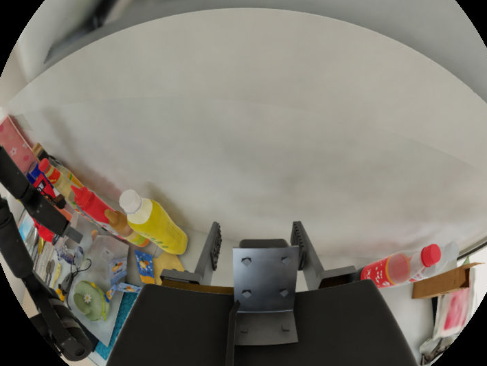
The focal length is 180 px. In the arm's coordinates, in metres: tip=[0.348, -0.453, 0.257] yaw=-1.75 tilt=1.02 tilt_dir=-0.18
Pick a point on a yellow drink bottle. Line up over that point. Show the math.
Yellow drink bottle: pixel (164, 232)
Where the gripper would land: (252, 267)
Error right in the picture ≈ -0.149 m
Error up in the picture ≈ 0.031 m
Picture right, in the arm's axes = (cos(yaw), sin(yaw)) = (cos(-1.75), sin(-1.75)) = (-0.178, -0.984)
Picture up, in the arm's axes = (-sin(yaw), cos(yaw)) = (0.984, -0.178)
Move = error right × picture right + error up × picture up = -0.149 × (-0.178, -0.984) + 0.031 × (0.984, -0.178) = (0.057, 0.141) m
Goal = tip + move = (0.348, -0.453) + (0.057, 0.141) = (0.405, -0.312) m
Distance to move = √(0.057² + 0.141²) = 0.152 m
Lined up to begin with (within 0.02 m)? 0.152 ≥ 0.02, so no
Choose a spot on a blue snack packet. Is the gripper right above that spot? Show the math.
Blue snack packet: pixel (119, 264)
Where the gripper would land: (252, 267)
Error right in the picture ≈ -0.301 m
Error up in the picture ≈ -0.037 m
Picture right, in the arm's axes = (cos(yaw), sin(yaw)) = (cos(-1.75), sin(-1.75)) = (-0.178, -0.984)
Picture up, in the arm's axes = (-sin(yaw), cos(yaw)) = (0.984, -0.178)
Move = error right × picture right + error up × picture up = -0.301 × (-0.178, -0.984) + (-0.037) × (0.984, -0.178) = (0.017, 0.303) m
Goal = tip + move = (0.348, -0.453) + (0.017, 0.303) = (0.365, -0.150) m
Distance to move = √(0.017² + 0.303²) = 0.303 m
Lined up (within 0.02 m)? 0.303 ≥ 0.02, so no
